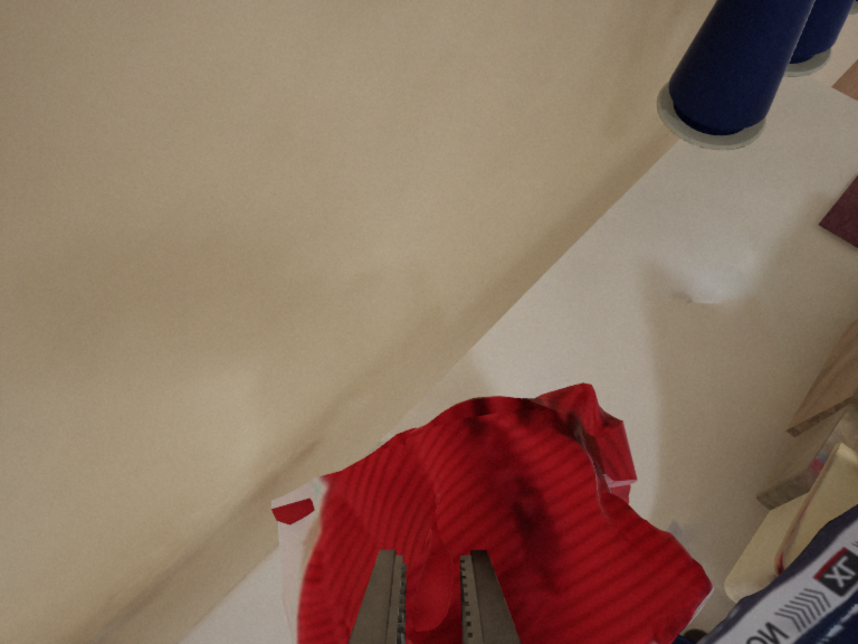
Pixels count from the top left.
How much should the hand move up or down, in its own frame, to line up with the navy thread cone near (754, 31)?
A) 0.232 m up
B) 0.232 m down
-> A
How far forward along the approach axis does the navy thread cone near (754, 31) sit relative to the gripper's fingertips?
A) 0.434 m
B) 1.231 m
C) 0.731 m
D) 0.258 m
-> D
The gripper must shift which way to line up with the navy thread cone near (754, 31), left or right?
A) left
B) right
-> B
